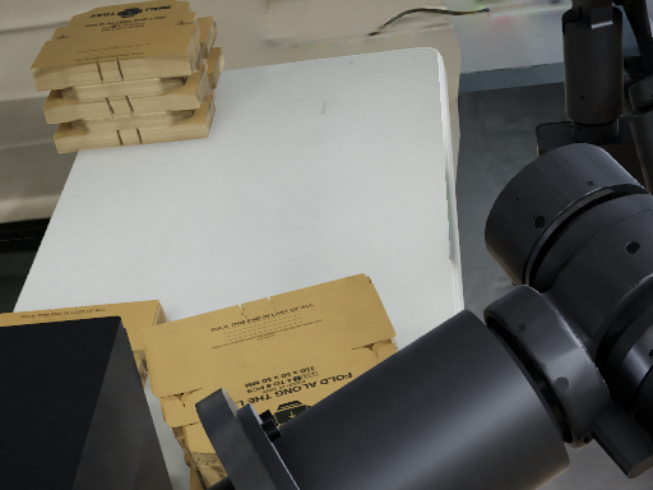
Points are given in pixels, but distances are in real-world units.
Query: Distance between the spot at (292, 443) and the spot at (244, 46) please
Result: 2.50 meters
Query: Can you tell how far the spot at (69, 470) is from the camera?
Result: 0.55 meters
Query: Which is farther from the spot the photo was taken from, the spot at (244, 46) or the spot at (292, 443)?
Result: The spot at (244, 46)
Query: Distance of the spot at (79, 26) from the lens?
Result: 2.14 meters
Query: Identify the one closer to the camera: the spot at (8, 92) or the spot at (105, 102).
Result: The spot at (105, 102)
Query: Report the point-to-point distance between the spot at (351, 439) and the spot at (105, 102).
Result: 1.53 meters
